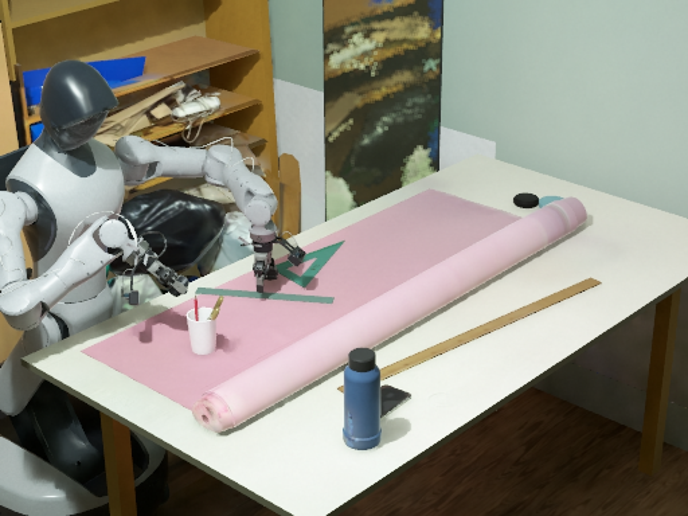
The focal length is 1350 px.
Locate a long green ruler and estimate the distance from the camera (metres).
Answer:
(246,292), 4.030 metres

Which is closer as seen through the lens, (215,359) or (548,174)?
(215,359)

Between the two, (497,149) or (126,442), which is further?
(497,149)

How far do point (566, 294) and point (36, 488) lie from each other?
1.704 m

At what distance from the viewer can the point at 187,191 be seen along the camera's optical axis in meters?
5.575

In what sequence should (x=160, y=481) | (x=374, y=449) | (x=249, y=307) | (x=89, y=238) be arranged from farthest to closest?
1. (x=160, y=481)
2. (x=249, y=307)
3. (x=89, y=238)
4. (x=374, y=449)

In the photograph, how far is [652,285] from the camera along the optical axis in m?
4.069

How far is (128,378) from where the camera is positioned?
11.803 feet

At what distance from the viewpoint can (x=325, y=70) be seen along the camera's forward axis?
544.3 centimetres

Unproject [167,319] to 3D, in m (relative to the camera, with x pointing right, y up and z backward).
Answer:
(-0.509, -0.176, -3.888)

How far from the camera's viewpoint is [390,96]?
525.4 cm

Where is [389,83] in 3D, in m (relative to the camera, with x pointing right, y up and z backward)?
(0.175, 0.675, -5.237)

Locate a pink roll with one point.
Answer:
[393,243]

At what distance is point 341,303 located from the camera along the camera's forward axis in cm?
397.1

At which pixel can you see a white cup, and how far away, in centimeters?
(207,332), 366.3 centimeters

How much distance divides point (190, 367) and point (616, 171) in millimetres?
1805

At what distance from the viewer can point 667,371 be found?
14.957ft

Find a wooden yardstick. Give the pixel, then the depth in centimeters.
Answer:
(434,351), 370.7 centimeters

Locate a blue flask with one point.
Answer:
(360, 432)

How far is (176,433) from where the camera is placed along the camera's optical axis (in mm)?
3358

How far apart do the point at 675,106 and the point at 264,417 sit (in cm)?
186.9

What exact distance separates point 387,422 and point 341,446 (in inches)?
6.19
